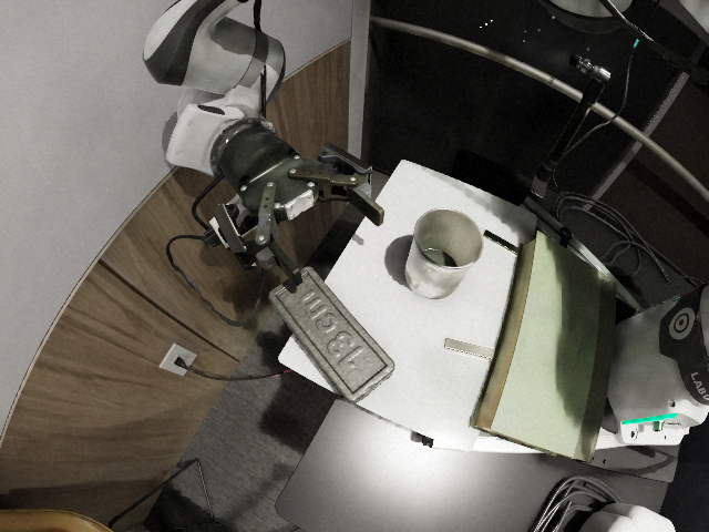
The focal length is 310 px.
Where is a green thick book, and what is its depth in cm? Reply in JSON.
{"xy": [563, 386], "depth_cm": 22.9}
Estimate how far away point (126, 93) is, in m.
0.33
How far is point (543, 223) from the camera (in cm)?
36.0
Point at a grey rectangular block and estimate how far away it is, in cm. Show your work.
Position in the image: (330, 318)
Endpoints: (308, 353), (352, 315)
Apparent size = sqrt((352 - 308)^2 + (353 - 315)^2) = 58 px
Real size ≈ 5.0 cm
Distance from the camera = focal length * real size / apparent size = 310 * 5.0 / 58 = 26.7 cm
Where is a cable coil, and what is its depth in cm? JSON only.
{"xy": [544, 513], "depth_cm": 22.5}
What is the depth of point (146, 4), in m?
0.26
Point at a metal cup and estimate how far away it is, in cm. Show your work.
Position in the image: (456, 242)
Endpoints: (435, 299), (455, 209)
Apparent size = sqrt((455 - 435)^2 + (299 - 209)^2) = 92 px
Real size ≈ 8.8 cm
Distance from the camera = focal length * real size / apparent size = 310 * 8.8 / 92 = 29.7 cm
